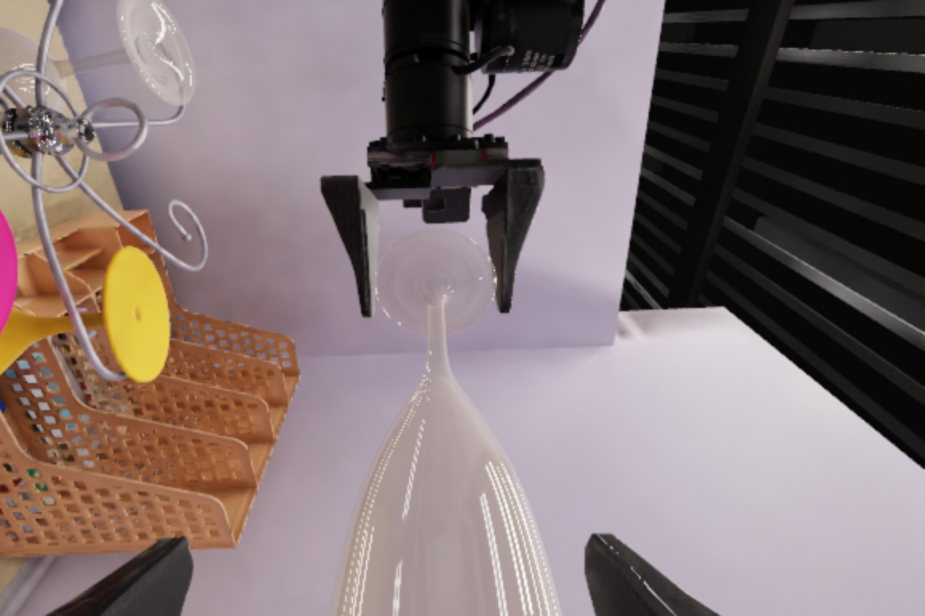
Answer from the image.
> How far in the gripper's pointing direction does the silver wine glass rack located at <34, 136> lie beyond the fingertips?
Roughly 90 millimetres
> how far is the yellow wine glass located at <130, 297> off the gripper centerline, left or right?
148 millimetres to the left
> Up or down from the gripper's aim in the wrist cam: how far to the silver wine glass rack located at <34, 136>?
149 millimetres up
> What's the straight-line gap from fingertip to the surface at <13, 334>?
Roughly 243 millimetres
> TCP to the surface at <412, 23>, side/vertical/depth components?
5 millimetres to the right, 242 millimetres up, 139 millimetres forward
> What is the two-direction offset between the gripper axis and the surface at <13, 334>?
201 millimetres to the left, 57 millimetres up
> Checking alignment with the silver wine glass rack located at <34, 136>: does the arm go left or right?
Left
